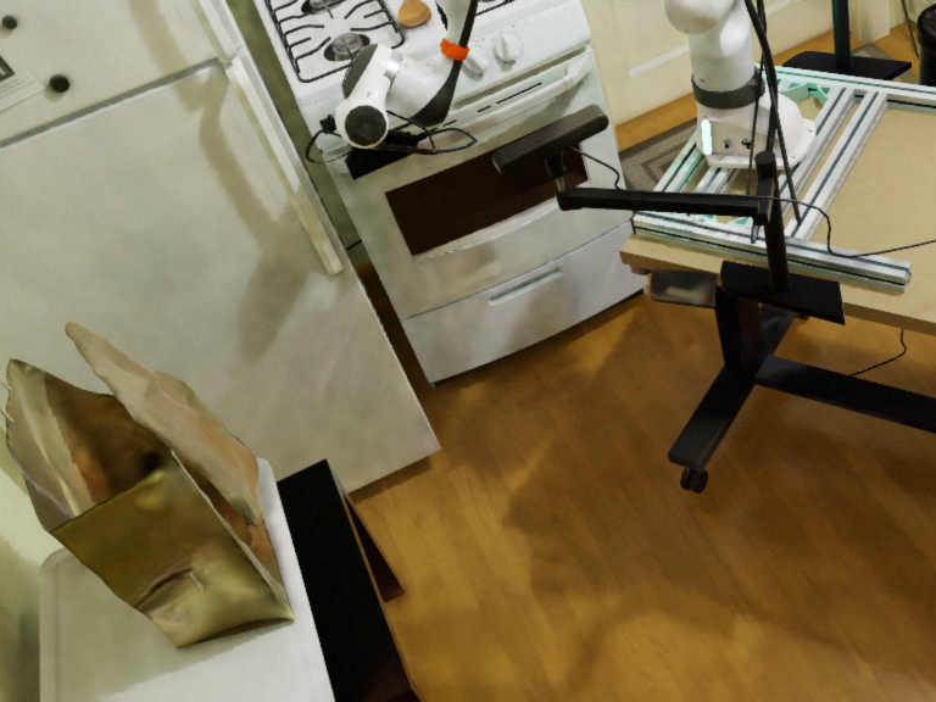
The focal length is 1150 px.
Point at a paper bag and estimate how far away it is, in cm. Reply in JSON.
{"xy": [195, 488], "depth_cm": 163.9}
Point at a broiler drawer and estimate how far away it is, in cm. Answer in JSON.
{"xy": [597, 261], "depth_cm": 281.7}
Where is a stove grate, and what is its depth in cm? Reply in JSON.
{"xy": [274, 17], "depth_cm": 248.6}
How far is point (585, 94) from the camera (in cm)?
251.3
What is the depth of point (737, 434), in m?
2.68
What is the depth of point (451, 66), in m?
1.99
